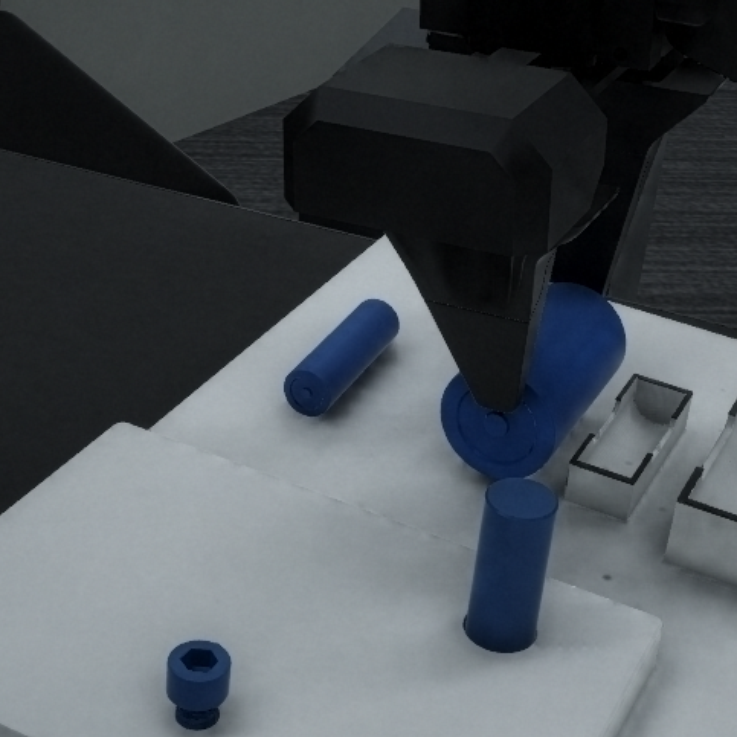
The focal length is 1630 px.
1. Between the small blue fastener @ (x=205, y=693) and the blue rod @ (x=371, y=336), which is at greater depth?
blue rod
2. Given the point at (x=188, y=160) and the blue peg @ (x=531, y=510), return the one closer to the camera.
blue peg @ (x=531, y=510)
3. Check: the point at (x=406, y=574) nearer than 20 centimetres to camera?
No.
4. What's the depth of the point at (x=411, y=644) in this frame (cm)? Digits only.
36.4
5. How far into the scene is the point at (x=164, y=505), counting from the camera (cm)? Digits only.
40.0
